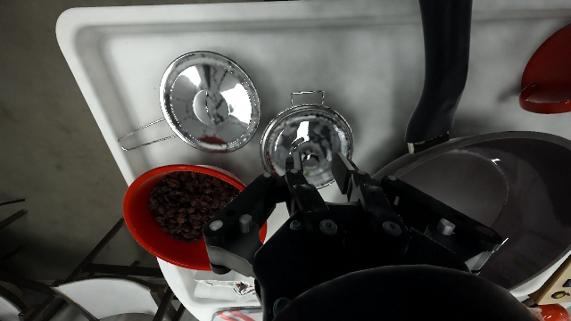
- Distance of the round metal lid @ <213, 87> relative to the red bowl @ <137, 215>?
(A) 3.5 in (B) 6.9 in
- B
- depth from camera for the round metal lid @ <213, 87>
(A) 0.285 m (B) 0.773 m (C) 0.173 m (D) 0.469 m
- C
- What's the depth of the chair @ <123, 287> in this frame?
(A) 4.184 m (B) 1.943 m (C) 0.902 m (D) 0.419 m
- C
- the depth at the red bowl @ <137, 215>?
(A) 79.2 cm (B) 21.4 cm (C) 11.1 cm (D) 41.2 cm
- B
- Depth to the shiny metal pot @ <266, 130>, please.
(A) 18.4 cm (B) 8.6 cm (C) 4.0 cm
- A
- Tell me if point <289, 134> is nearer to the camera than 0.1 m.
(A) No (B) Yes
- A
